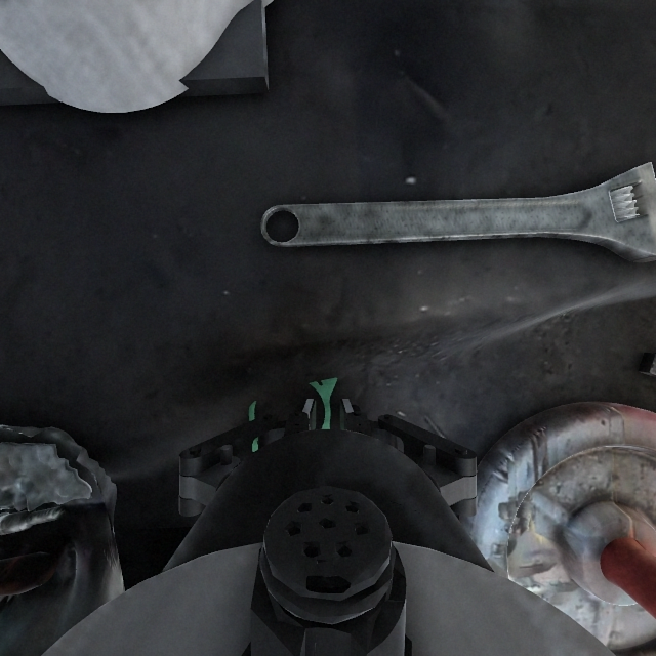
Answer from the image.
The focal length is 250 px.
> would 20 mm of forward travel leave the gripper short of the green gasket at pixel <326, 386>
no
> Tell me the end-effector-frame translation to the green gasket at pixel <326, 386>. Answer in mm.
1 mm left / 20 mm up / 7 mm forward
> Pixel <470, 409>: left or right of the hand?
right
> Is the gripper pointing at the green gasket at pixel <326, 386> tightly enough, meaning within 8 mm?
no
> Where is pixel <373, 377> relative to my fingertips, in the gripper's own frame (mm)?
37 mm right / 27 mm up / 10 mm forward
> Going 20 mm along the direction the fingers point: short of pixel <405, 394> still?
no
